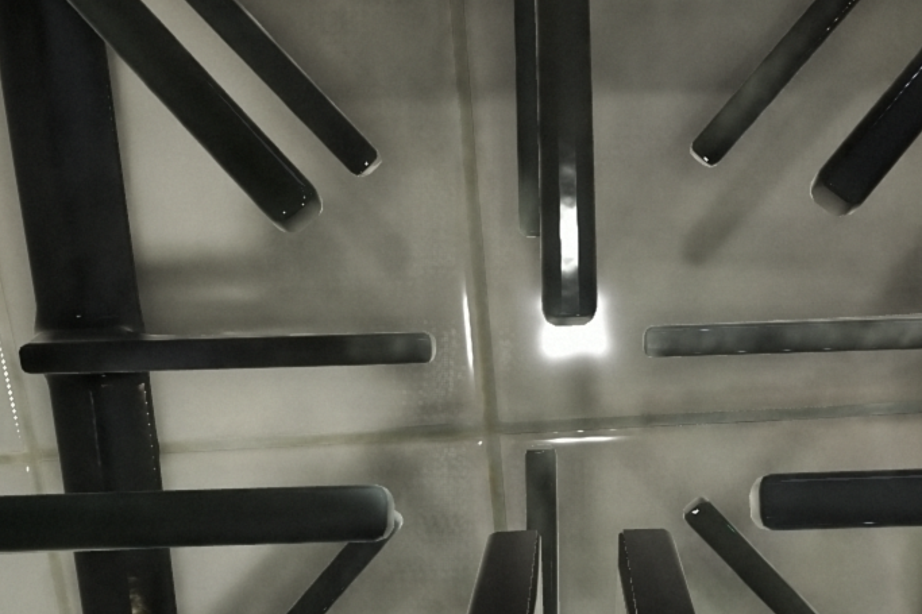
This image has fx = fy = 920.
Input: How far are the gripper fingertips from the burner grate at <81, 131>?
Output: ~6.3 inches
